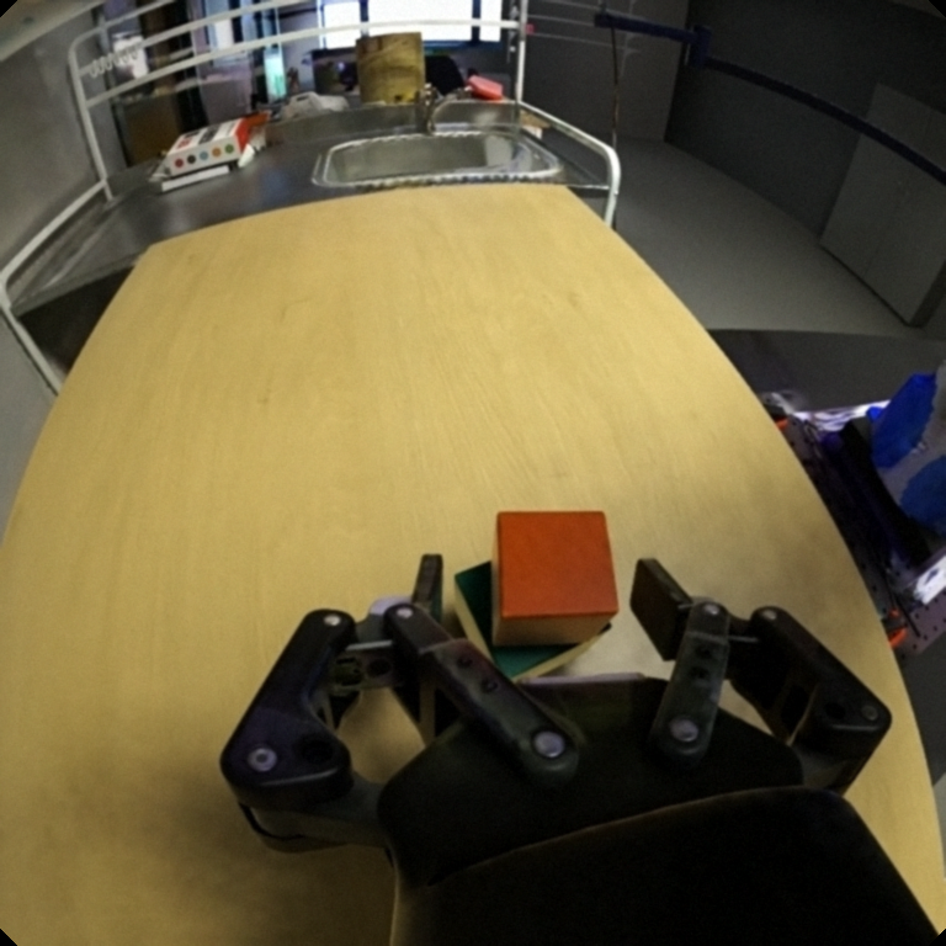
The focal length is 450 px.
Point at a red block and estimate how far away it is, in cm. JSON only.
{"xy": [577, 593], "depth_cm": 13.9}
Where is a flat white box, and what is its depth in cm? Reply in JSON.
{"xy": [198, 175], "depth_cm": 70.3}
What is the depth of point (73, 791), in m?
0.139
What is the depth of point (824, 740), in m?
0.063
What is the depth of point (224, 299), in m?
0.394
